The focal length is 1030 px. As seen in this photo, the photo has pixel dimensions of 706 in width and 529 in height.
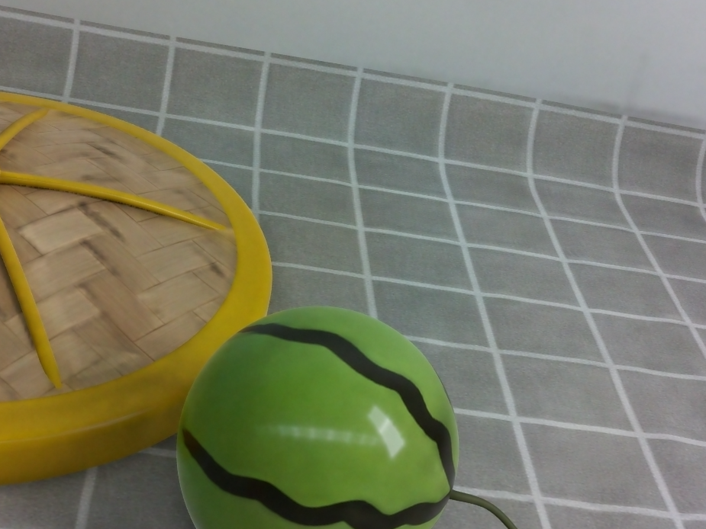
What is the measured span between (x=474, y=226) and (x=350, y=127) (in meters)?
0.09

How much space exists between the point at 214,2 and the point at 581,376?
25.1 centimetres

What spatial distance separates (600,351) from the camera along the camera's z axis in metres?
0.42

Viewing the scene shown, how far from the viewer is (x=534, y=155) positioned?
0.55 meters

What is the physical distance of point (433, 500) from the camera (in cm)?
26.5

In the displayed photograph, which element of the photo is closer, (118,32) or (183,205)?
(183,205)

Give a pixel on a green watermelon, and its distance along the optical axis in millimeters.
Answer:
[369, 414], 253 millimeters

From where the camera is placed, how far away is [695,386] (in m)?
0.41

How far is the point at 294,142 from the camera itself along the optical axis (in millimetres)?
513

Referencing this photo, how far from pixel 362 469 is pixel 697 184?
37.3cm

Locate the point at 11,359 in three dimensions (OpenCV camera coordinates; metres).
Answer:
(-0.103, 0.029, 0.307)

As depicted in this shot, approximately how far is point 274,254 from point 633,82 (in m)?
0.23

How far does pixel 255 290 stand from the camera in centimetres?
37.2

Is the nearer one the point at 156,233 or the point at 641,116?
the point at 156,233

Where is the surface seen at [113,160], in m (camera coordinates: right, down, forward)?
(-0.096, -0.042, 0.409)

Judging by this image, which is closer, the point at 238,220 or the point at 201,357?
the point at 201,357

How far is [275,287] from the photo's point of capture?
40.7 centimetres

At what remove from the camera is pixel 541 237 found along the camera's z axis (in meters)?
0.49
